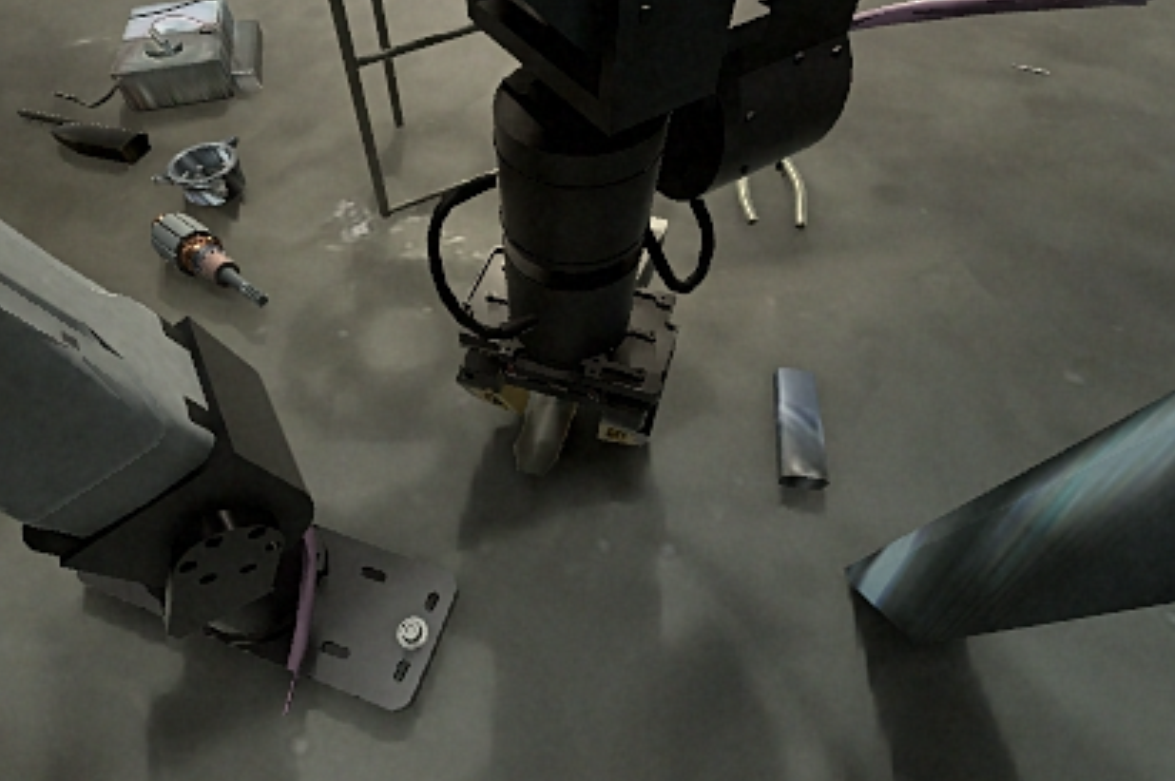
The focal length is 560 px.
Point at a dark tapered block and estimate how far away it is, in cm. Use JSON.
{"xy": [109, 143], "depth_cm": 51.2}
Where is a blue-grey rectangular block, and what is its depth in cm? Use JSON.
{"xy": [794, 397], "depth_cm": 34.9}
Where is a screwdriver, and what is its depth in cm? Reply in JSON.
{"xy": [546, 448], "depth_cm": 32.1}
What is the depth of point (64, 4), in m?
0.721
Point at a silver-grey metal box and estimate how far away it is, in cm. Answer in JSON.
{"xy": [212, 69], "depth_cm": 55.7}
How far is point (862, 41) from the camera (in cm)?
61.6
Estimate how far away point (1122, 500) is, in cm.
15.5
